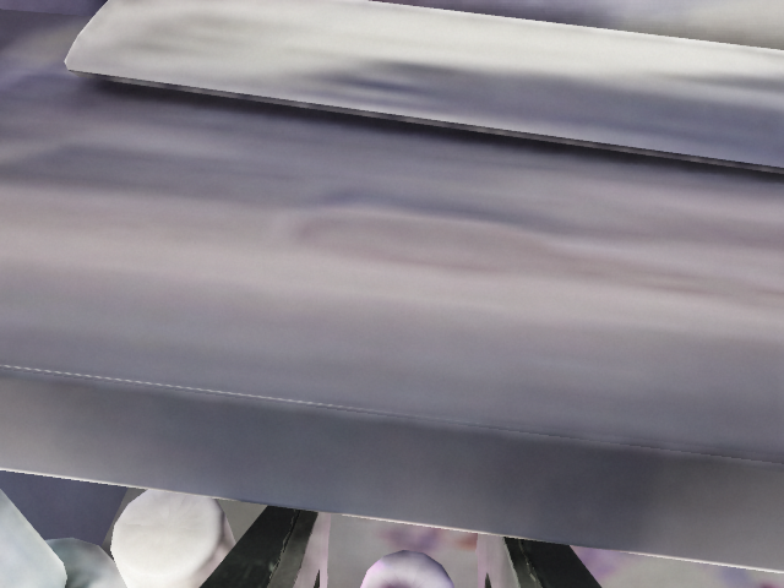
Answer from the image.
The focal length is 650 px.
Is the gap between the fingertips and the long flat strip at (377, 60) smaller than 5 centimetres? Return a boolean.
false

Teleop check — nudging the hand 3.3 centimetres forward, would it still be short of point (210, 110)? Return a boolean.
false

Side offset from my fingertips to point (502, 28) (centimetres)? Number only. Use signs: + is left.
-1.2

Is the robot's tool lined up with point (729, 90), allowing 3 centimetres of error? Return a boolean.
false

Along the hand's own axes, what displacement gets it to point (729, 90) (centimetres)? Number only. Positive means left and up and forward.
-4.0, +5.9, +1.6

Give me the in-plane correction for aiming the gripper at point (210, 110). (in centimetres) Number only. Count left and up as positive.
+2.7, +5.6

